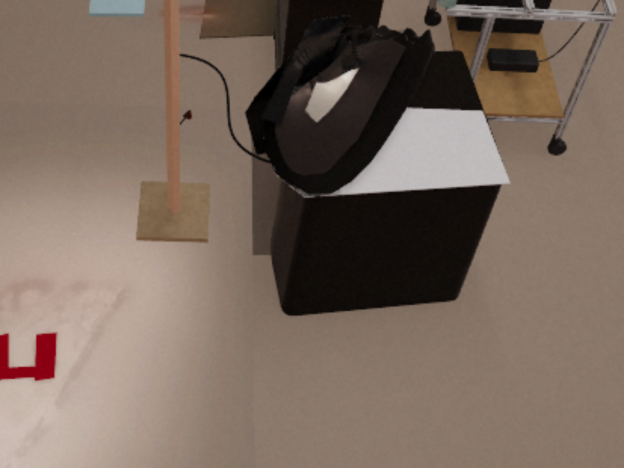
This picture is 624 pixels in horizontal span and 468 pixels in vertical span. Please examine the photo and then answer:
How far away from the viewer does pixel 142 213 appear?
2.65 m

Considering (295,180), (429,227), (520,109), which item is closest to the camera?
(295,180)

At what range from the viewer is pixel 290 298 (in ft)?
8.13

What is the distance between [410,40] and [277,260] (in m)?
0.63

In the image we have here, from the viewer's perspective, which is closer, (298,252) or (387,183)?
(387,183)

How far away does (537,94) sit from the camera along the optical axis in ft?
9.29

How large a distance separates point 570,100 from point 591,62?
15.5cm

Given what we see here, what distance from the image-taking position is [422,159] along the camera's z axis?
222.5 cm

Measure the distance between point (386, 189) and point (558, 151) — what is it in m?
0.94

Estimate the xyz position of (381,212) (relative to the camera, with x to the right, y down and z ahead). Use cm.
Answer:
(15.1, -4.8, 223.8)

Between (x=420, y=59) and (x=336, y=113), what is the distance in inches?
11.64

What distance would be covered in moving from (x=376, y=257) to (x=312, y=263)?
0.15 m

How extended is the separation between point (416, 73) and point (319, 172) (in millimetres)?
391

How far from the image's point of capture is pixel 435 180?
86.37 inches

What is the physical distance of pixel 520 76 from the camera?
112.86 inches

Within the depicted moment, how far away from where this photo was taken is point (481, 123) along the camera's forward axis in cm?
230.6

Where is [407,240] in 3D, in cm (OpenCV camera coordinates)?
(21.7, 1.5, 234.7)

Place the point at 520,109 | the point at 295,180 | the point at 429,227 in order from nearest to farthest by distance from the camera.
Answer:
the point at 295,180 → the point at 429,227 → the point at 520,109

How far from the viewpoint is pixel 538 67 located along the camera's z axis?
289.6 cm

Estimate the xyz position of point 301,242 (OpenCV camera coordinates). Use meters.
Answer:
(-0.023, 0.018, 2.297)

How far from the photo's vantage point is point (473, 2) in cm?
286.0

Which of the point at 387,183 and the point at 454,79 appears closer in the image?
the point at 387,183
